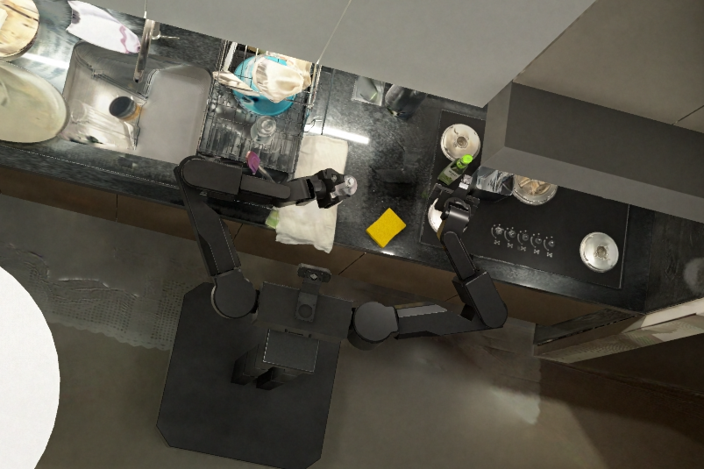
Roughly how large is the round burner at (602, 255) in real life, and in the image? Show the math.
Actual span ≈ 13.3 cm
Edge pixels: (584, 237), (613, 266)
Apparent span = √((613 - 584)² + (266 - 237)²) = 41 px
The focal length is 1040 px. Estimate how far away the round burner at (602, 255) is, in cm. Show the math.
Distance from the camera = focal length × actual span / apparent span = 1040 × 13.3 / 41 = 337.4 cm
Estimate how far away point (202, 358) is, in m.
3.77
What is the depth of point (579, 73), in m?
2.38
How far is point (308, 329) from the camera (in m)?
2.88
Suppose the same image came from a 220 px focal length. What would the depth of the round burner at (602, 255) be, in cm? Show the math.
Distance from the camera = focal length × actual span / apparent span = 220 × 13.3 / 41 = 71.4 cm
